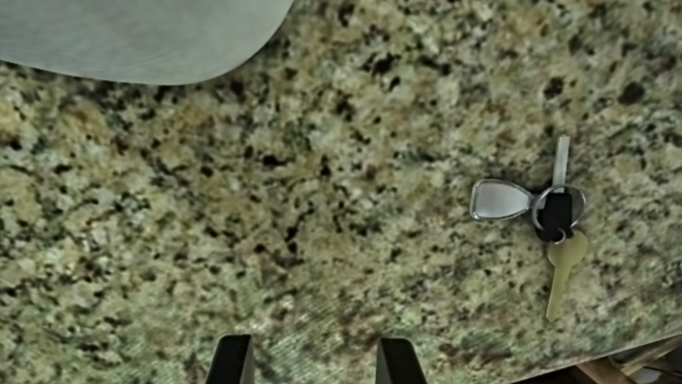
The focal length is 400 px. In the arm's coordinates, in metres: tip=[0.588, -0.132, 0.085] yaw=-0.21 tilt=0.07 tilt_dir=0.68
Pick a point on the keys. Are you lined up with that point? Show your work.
Keys: pixel (503, 205)
Going straight down, the gripper lands at: (299, 229)
Error right in the image: about 0.109 m
Error up in the image: about 0.013 m
Image right, in the arm's axes = (cos(yaw), sin(yaw)) = (cos(-0.21), sin(-0.21)) = (0.978, -0.208)
Image up, in the arm's axes = (-sin(yaw), cos(yaw)) = (0.208, 0.978)
Move = error right * image right + error up * image up = 0.109 * (0.978, -0.208) + 0.013 * (0.208, 0.978) = (0.109, -0.010) m
New position = tip + move = (0.588, -0.132) + (0.109, -0.010) = (0.697, -0.142) m
Distance to move = sqrt(0.109^2 + (-0.010)^2) = 0.109 m
Lined up (within 0.02 m)? 0.109 >= 0.02, so no
